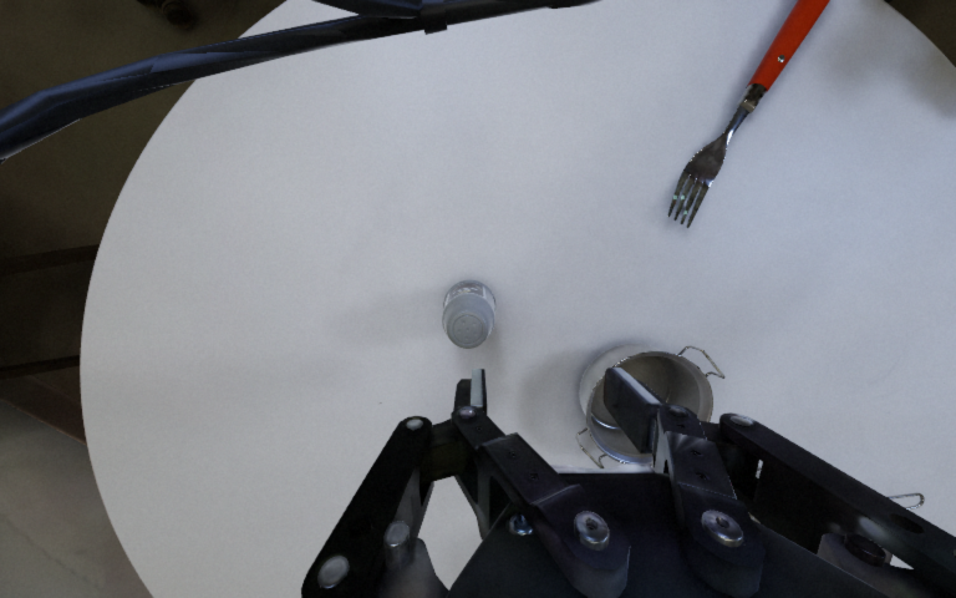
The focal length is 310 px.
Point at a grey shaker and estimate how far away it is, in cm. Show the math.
Position in the image: (469, 307)
Opposite edges: (442, 314), (495, 314)
Apparent span = 495 - 442 = 53 px
Actual span ≈ 3.7 cm
Distance = focal length × actual span / apparent span = 310 × 3.7 / 53 = 21.6 cm
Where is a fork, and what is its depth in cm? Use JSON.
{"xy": [804, 20], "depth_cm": 21.8}
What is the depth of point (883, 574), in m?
0.066
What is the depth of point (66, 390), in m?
1.077
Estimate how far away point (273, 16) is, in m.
0.227
